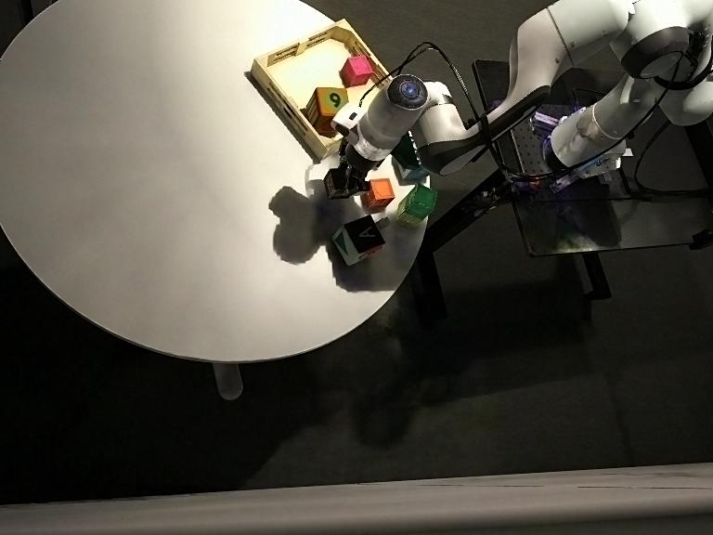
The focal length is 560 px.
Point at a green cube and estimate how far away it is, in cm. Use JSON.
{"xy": [423, 202], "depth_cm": 130.6}
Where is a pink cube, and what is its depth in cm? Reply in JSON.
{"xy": [356, 70], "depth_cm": 143.4}
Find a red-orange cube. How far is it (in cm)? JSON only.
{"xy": [385, 193], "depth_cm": 134.1}
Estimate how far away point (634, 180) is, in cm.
163.8
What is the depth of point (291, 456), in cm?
183.2
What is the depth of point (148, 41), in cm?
131.0
